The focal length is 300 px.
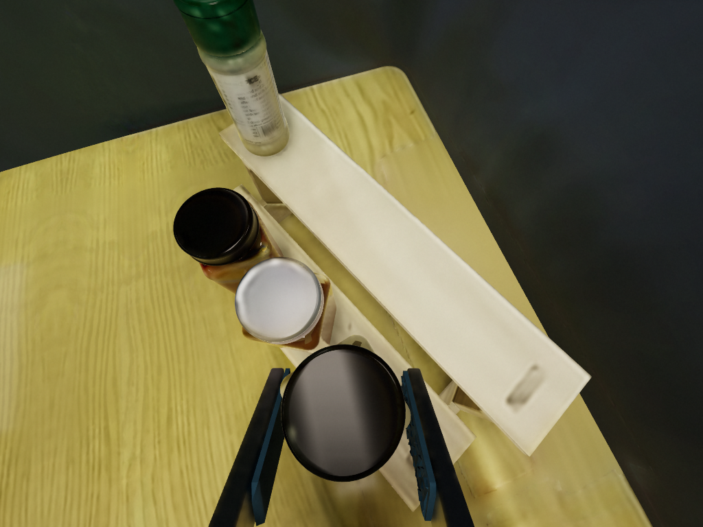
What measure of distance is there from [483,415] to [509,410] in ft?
0.065

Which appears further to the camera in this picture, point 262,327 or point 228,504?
point 262,327

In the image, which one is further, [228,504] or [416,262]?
[416,262]

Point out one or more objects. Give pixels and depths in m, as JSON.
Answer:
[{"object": "green capped spice bottle", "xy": [255, 103], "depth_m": 0.177}]

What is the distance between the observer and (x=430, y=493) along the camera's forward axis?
0.307 feet

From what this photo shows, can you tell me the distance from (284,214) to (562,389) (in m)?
0.275

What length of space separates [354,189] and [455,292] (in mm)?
98

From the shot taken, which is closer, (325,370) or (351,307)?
(325,370)

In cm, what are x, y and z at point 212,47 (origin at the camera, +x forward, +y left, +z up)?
(14.5, 6.7, 10.4)

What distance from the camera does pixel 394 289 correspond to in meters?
0.189

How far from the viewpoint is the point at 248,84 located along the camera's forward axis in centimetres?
16.5

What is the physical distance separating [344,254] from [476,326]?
0.092m

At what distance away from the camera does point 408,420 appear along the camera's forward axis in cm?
11.9

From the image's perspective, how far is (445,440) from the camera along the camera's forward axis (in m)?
0.218

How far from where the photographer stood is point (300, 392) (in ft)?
0.336

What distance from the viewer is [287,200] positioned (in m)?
0.210

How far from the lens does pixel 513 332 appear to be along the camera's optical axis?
0.594ft

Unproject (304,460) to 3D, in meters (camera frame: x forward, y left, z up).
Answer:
(0.096, 0.015, -0.063)
